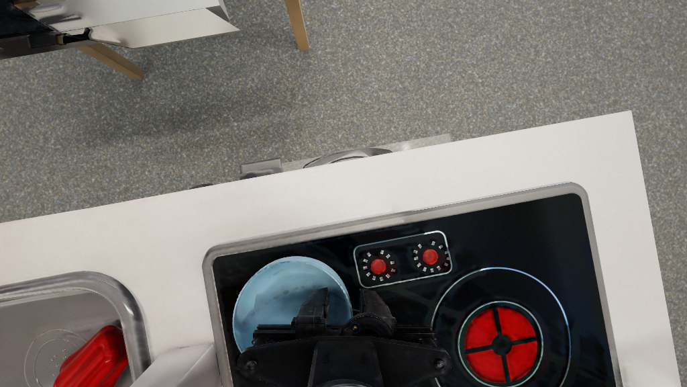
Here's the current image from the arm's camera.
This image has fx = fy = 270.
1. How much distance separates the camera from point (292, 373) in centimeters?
About 13cm
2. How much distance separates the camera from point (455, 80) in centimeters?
About 78cm
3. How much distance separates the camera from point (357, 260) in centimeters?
About 21cm
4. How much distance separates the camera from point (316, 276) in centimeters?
About 20cm
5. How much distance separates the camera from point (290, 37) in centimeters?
About 77cm
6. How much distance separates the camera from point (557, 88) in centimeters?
About 78cm
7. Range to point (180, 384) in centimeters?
About 17cm
